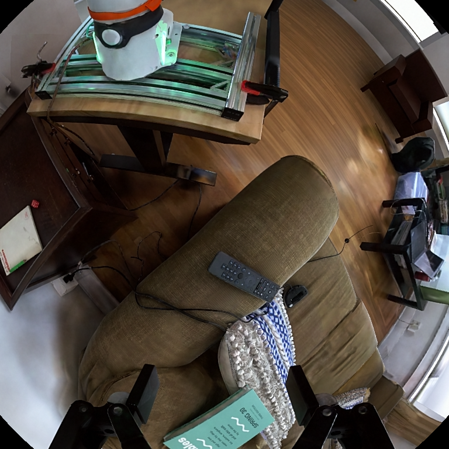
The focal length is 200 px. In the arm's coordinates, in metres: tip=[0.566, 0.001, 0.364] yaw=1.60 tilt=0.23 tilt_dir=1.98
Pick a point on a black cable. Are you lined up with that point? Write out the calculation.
Black cable: pixel (169, 305)
Where the gripper would land: (192, 272)
Gap right in the picture ~ -0.050 m
Gap up in the picture ~ -0.064 m
Picture right, in the arm's axes = (cos(yaw), sin(yaw)) = (cos(1.60), sin(1.60)) = (-0.029, 1.000)
Picture up, in the arm's axes = (-sin(yaw), cos(yaw)) = (-1.000, -0.029)
Move = gap right * picture right + gap up * picture up = -0.050 * (-0.029, 1.000) + (-0.064) * (-1.000, -0.029) = (0.065, -0.048) m
New position = tip + move = (0.566, 0.001) + (0.065, -0.048) = (0.631, -0.047) m
Length of the move = sqrt(0.065**2 + (-0.048)**2) = 0.081 m
Lined up (within 0.02 m)? 0.081 >= 0.02, so no
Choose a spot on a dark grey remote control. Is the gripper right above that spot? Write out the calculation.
Dark grey remote control: pixel (221, 268)
Where the gripper would land: (192, 272)
Gap right in the picture ~ 0.051 m
Gap up in the picture ~ 0.018 m
Picture right, in the arm's axes = (cos(yaw), sin(yaw)) = (cos(1.60), sin(1.60)) = (-0.029, 1.000)
Picture up, in the arm's axes = (-sin(yaw), cos(yaw)) = (-1.000, -0.029)
Move = gap right * picture right + gap up * picture up = 0.051 * (-0.029, 1.000) + 0.018 * (-1.000, -0.029) = (-0.019, 0.050) m
New position = tip + move = (0.566, 0.001) + (-0.019, 0.050) = (0.547, 0.051) m
Length of the move = sqrt((-0.019)**2 + 0.050**2) = 0.053 m
Lined up (within 0.02 m)? 0.053 >= 0.02, so no
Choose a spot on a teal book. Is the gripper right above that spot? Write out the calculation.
Teal book: pixel (244, 413)
Where the gripper would land: (192, 272)
Gap right in the picture ~ 0.086 m
Gap up in the picture ~ -0.324 m
Picture right, in the arm's axes = (cos(yaw), sin(yaw)) = (cos(1.60), sin(1.60)) = (-0.029, 1.000)
Picture up, in the arm's axes = (-sin(yaw), cos(yaw)) = (-1.000, -0.029)
Move = gap right * picture right + gap up * picture up = 0.086 * (-0.029, 1.000) + (-0.324) * (-1.000, -0.029) = (0.322, 0.095) m
New position = tip + move = (0.566, 0.001) + (0.322, 0.095) = (0.888, 0.096) m
Length of the move = sqrt(0.322**2 + 0.095**2) = 0.336 m
Lined up (within 0.02 m)? 0.336 >= 0.02, so no
